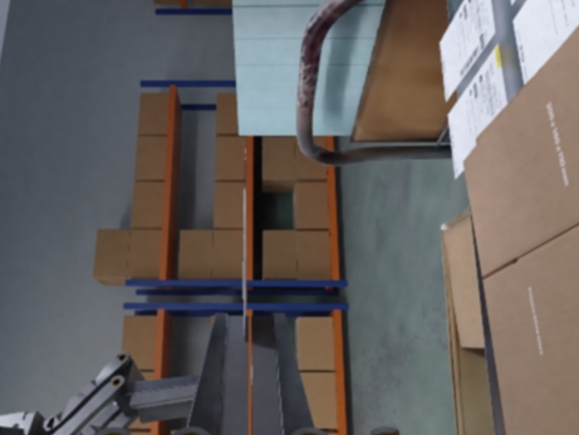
1. What's the straight distance from point 337,116 over to the white shipping label seen at 469,34? No need to be exact. Tell me briefly.
Around 53 cm, point to point.
2. What's the straight distance from point 549,306 over to point 363,123? No need to be exact. Tell me briefly.
Around 81 cm, point to point.
3. What's the straight distance from point 288,79 over to point 392,106? No need to be exact. Tell me briefly.
Around 21 cm, point to point.
4. What's the straight distance from point 273,82 over to point 551,99? No need to be exact. Tell me briefly.
Around 70 cm, point to point.
